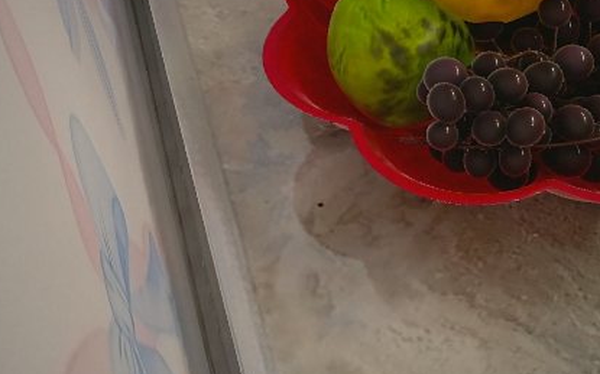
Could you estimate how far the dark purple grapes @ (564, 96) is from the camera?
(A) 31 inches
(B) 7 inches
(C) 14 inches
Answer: (C) 14 inches
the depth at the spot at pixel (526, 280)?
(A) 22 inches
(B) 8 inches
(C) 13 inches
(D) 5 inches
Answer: (C) 13 inches
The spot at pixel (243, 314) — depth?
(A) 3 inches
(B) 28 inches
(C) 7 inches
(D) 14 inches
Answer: (D) 14 inches
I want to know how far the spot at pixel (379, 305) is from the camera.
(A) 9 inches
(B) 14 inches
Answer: (B) 14 inches
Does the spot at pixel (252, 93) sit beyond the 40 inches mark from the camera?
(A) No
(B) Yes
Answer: (A) No
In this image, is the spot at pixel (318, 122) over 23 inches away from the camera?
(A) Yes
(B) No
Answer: (B) No
